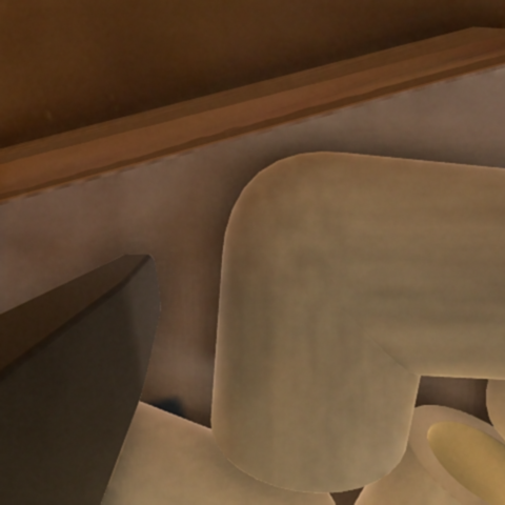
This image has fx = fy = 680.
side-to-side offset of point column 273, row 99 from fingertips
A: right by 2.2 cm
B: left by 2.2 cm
B
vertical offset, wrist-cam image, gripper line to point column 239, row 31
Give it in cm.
Up by 1.7 cm
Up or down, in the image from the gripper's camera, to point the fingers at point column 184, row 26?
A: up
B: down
A
